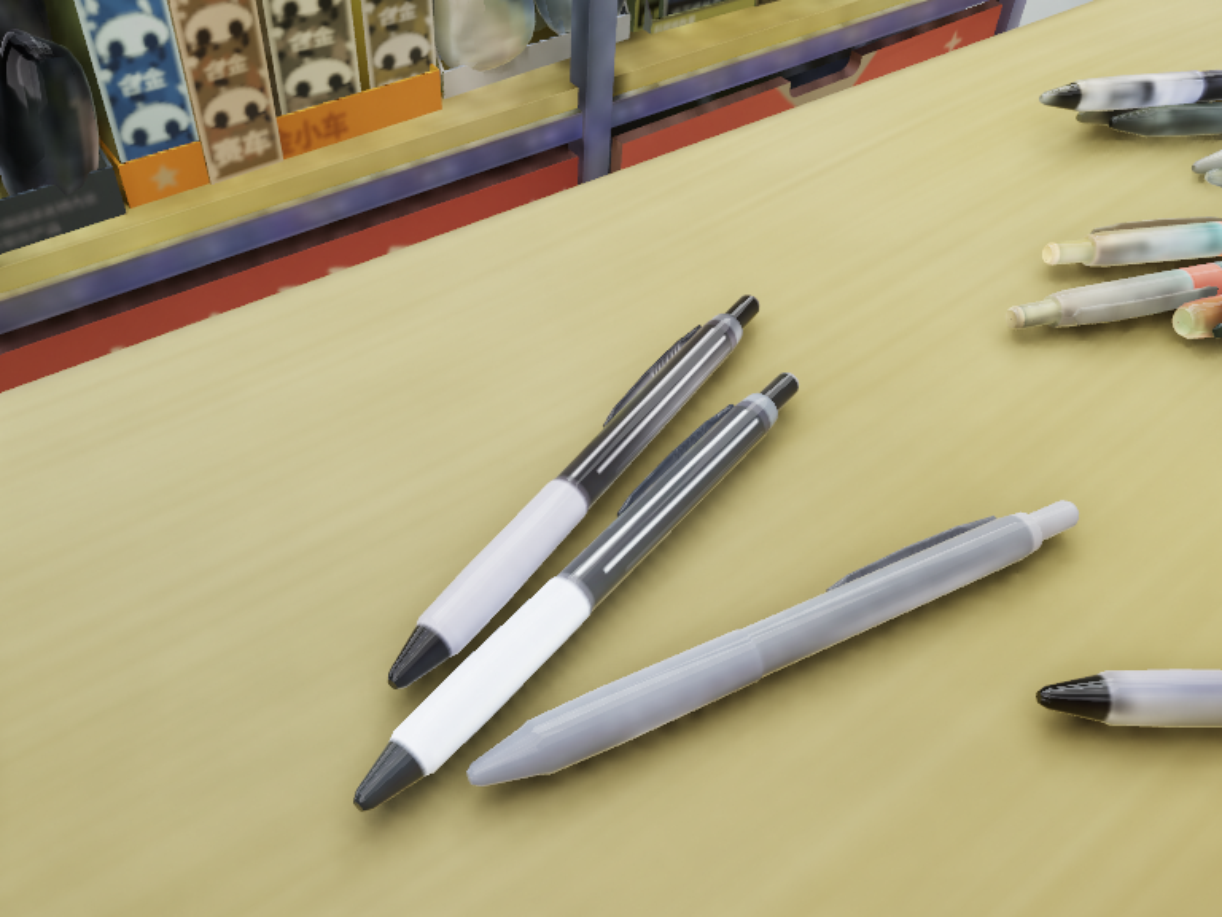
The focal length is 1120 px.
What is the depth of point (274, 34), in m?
0.963
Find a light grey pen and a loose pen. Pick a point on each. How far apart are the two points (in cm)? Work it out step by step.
Light grey pen: pixel (678, 675), depth: about 20.6 cm
Loose pen: pixel (1114, 707), depth: about 20.9 cm
Difference in the image plane: about 8.2 cm
Depth difference = 20.9 - 20.6 = 0.3 cm
Straight-line distance = sqrt(difference in the image plane^2 + depth difference^2) = sqrt(8.2^2 + 0.3^2) = 8.2 cm
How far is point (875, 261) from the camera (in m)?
0.322
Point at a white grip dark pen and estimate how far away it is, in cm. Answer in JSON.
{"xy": [546, 618], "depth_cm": 21.4}
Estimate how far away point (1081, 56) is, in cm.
42.6
